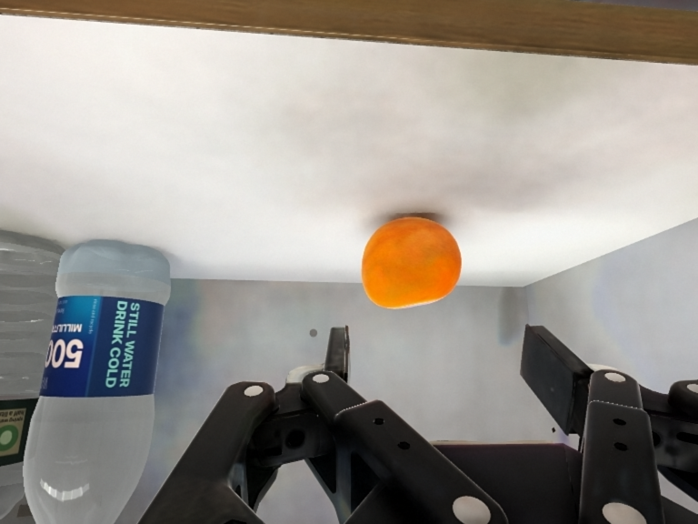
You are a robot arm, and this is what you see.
How far should the hand move laterally to line up with the orange toy fruit? Measure in millimetres. Digits only. Use signs: + is right. Answer: -10
The plastic water bottle seen at x=89, y=395: offset from the fingertips, in the hand frame? Measure in millimetres. Digits only. Positive means right and down and forward. Answer: (-192, 67, 64)
Determine if the end effector, advanced 80 mm along its pointing direction, would still be short of the orange toy fruit. Answer yes or no. Answer: No.
Up or down from the gripper's aim in the wrist cam: how far to the orange toy fruit? Measure in millimetres. Digits only. Positive means down. Answer: -23
How far does the camera sit from point x=363, y=385? Measure in millimetres. Digits only. Answer: 391
find the forward offset of point x=5, y=171 from the fingertips along the gripper's pointing direction
Measure in millimetres. Digits only. Answer: 30
